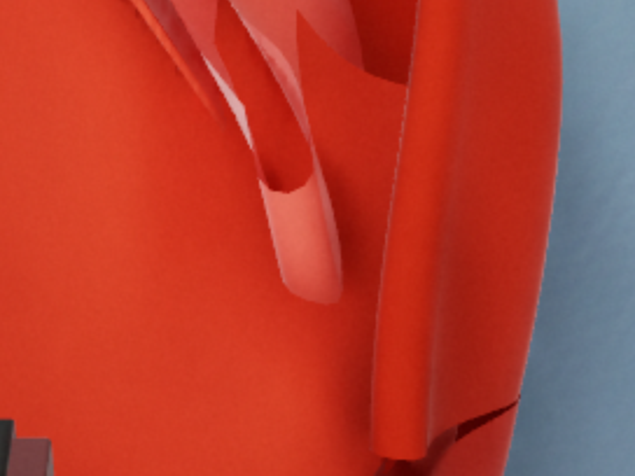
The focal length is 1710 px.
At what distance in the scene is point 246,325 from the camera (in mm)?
210

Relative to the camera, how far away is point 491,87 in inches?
8.27

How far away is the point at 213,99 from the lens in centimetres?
22.3

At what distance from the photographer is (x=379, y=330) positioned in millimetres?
203

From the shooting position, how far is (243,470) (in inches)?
7.77

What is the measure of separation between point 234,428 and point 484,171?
44mm

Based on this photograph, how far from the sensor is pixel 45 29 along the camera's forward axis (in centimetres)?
22.2

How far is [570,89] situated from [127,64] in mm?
113

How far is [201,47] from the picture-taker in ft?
0.708

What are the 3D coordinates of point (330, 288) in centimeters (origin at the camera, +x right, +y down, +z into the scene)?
(0.2, 0.6, 21.5)

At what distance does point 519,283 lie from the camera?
0.224m

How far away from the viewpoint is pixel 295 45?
0.234 m

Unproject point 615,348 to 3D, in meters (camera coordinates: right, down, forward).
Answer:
(0.053, 0.020, 0.308)

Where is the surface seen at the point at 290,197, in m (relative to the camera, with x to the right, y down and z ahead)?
(-0.003, -0.005, 0.202)
